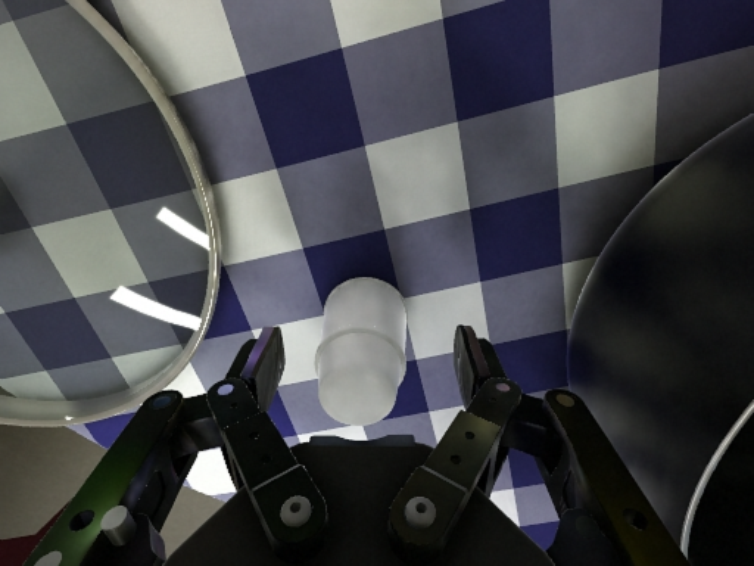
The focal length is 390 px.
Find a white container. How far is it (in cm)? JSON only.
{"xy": [370, 375], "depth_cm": 14.6}
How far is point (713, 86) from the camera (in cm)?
16.9
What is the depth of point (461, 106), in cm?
17.3
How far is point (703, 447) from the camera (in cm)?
11.5
